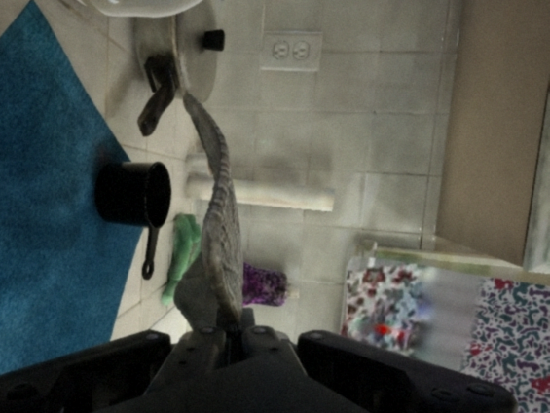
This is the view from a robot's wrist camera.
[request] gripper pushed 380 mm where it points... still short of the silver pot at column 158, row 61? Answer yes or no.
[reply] no
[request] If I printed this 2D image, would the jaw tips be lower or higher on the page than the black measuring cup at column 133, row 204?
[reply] In the 2D image, the jaw tips appear lower than the black measuring cup at column 133, row 204.
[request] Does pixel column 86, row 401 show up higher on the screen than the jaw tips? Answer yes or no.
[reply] No.
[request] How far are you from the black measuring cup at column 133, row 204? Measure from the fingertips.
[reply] The fingertips are 24.9 cm from the black measuring cup at column 133, row 204.
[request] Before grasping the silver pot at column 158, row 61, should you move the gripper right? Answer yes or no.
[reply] no
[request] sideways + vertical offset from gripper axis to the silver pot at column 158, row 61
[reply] The in-plane displacement from the gripper axis to the silver pot at column 158, row 61 amounts to 9.8 cm left and 24.2 cm up.
